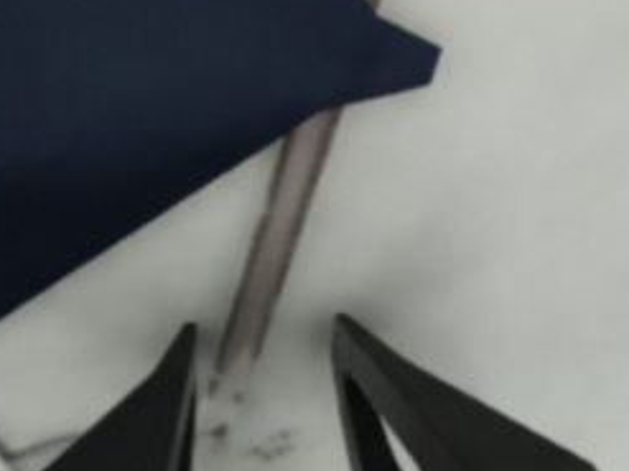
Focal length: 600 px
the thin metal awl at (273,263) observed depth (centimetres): 15
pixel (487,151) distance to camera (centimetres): 15
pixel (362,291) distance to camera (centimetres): 16
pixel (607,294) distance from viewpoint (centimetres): 17
